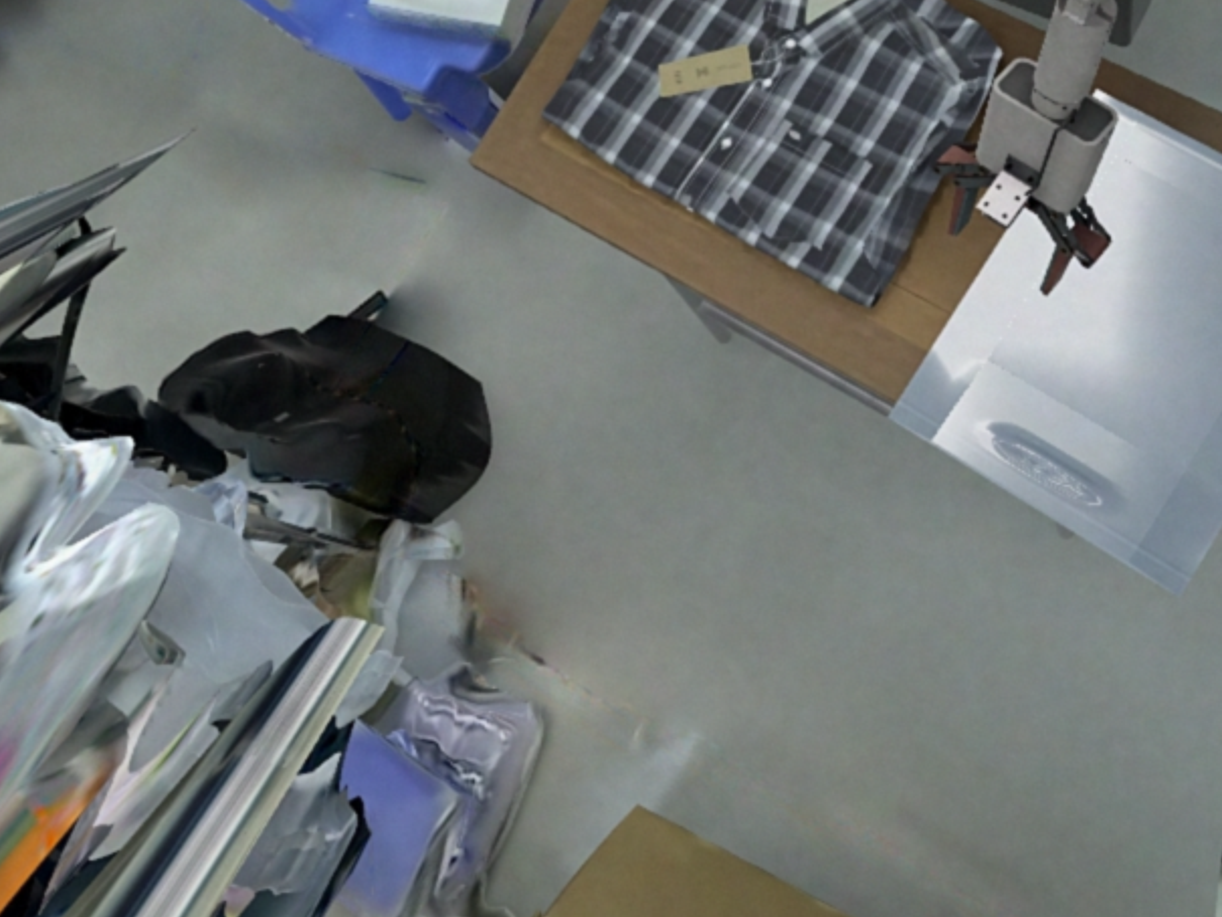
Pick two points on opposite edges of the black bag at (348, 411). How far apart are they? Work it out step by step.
Physical span ≈ 47.0 cm
Opposite edges: (178, 363), (490, 451)
Apparent span = √((490 - 178)² + (451 - 363)²) = 324 px
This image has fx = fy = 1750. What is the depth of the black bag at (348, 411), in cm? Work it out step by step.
Depth = focal length · physical span / apparent span = 1750 · 47.0 / 324 = 253.9 cm
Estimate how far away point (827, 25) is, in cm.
185.8
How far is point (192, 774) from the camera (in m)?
1.252
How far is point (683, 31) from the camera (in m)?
1.890
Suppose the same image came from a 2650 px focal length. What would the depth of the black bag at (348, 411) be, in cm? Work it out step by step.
Depth = focal length · physical span / apparent span = 2650 · 47.0 / 324 = 384.4 cm
